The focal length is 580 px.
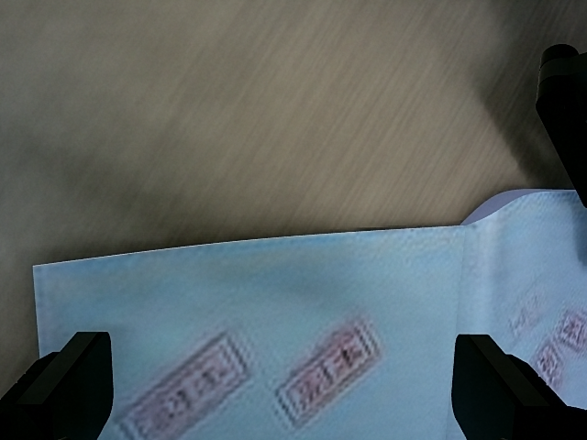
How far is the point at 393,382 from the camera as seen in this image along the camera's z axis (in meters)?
0.214

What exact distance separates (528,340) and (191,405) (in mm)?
145

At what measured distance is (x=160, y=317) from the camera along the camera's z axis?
161 mm

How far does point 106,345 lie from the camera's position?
5.54 inches

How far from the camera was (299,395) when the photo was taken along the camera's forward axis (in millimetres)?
193

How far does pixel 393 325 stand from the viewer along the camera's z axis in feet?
0.682

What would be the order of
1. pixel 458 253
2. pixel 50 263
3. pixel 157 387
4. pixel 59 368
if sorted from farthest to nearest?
pixel 458 253 > pixel 157 387 > pixel 50 263 > pixel 59 368

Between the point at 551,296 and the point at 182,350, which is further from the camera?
the point at 551,296

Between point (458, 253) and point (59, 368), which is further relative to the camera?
point (458, 253)

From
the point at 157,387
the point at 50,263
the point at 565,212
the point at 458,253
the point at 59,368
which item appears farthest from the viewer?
the point at 565,212

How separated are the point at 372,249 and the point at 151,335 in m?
0.077

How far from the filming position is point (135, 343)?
0.521 ft

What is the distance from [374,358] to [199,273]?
0.253 ft

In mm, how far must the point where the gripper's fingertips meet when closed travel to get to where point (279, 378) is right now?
38

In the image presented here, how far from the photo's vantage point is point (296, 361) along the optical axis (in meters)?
0.189

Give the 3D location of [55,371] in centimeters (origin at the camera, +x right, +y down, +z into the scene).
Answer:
(-4.8, 3.1, 11.9)

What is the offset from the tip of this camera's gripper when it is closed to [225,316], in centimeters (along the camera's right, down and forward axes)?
(-1.8, -0.7, 2.0)

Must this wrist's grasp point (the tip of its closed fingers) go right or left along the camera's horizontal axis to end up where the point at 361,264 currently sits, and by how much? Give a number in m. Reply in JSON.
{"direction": "right", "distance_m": 0.025}

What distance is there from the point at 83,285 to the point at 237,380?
58mm

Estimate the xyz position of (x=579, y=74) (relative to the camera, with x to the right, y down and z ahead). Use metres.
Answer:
(0.089, -0.045, 0.182)

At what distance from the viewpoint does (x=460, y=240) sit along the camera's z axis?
0.711 ft

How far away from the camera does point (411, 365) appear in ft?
0.711

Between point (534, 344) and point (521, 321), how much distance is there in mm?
17

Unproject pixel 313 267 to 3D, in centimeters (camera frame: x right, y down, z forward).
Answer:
(0.6, 1.5, 18.5)

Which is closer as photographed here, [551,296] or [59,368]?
[59,368]

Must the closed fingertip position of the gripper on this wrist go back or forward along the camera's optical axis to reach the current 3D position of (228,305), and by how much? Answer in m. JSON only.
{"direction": "forward", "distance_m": 0.020}

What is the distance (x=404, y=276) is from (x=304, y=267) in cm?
4.3
